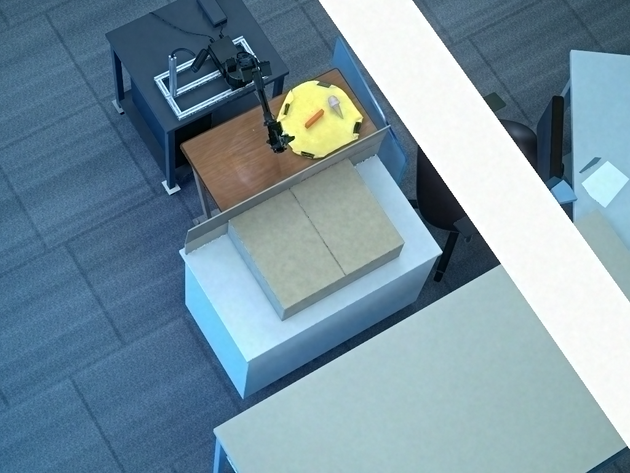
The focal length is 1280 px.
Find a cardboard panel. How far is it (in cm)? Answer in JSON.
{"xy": [212, 224], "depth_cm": 443.5}
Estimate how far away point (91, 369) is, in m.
5.004
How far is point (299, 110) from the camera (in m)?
4.723
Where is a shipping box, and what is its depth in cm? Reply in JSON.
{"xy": [329, 248], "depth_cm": 450.4}
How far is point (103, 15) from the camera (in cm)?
560.2
